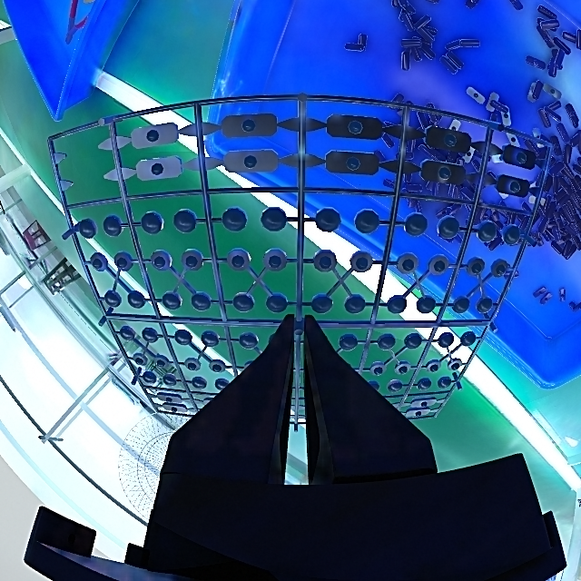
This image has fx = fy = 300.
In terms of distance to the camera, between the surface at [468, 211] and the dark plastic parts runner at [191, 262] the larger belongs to the surface at [468, 211].
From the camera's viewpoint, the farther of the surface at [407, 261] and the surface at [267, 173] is the surface at [267, 173].
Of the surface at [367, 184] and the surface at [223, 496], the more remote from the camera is the surface at [367, 184].
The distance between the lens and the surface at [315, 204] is 260 millimetres.
